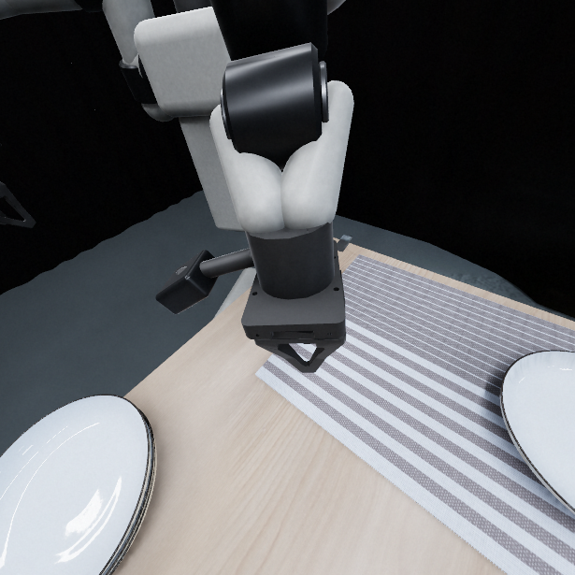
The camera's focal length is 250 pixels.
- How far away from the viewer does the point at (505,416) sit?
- Measured from the camera, the point at (505,416) is 251 millimetres away.
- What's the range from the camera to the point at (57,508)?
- By my estimate, the point at (57,508) is 242 millimetres from the camera.
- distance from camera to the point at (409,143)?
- By my estimate, the point at (409,143) is 1195 millimetres from the camera.
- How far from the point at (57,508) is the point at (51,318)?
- The point at (57,508) lies at a distance from the point at (51,318) of about 1601 millimetres.
